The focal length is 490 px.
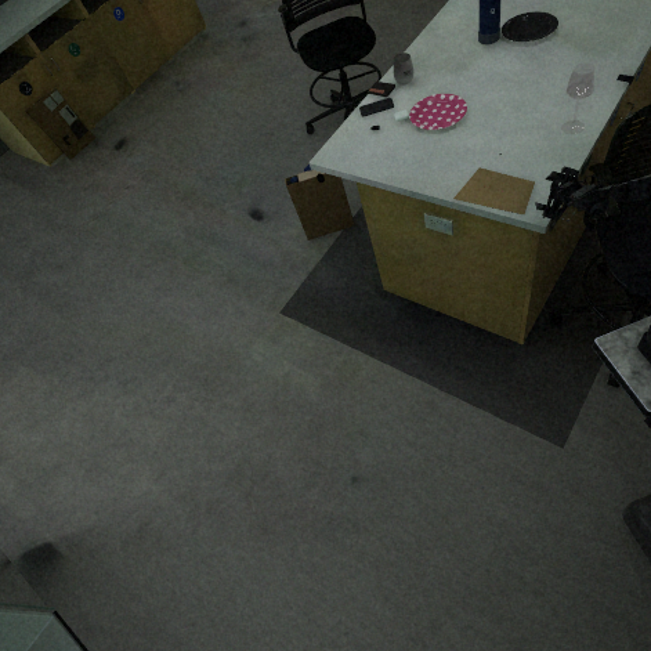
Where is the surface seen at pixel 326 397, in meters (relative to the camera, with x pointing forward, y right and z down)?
(2.452, 0.006, 0.355)

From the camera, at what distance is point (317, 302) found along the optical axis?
278.3 cm

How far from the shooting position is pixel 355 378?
2.469 m

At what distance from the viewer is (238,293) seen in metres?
2.965

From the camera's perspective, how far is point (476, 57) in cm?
211.3

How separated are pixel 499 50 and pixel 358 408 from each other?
67.14 inches

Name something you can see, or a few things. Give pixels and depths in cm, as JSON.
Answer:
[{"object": "tumbler", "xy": [404, 62], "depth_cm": 203.9}, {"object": "flat brown rectangle", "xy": [483, 184], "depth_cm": 170.7}, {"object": "blue water bottle", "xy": [487, 15], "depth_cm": 203.8}, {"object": "black swivel seat", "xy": [340, 64], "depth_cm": 300.7}, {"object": "dark round plate", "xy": [527, 29], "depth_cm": 212.3}]

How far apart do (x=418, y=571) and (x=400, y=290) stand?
1259 millimetres

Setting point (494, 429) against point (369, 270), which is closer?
point (494, 429)

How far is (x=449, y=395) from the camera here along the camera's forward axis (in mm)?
2300

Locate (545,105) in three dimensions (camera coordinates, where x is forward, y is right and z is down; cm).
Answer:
(184.7, 82.6, -82.7)

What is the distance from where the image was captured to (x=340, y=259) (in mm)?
2909

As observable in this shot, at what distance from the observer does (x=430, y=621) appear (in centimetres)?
185.8

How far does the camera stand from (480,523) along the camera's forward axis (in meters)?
1.989

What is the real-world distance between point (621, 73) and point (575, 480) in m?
1.570

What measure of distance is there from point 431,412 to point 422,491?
35.7 centimetres

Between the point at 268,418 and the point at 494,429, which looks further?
the point at 268,418

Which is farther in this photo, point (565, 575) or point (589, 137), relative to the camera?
point (565, 575)
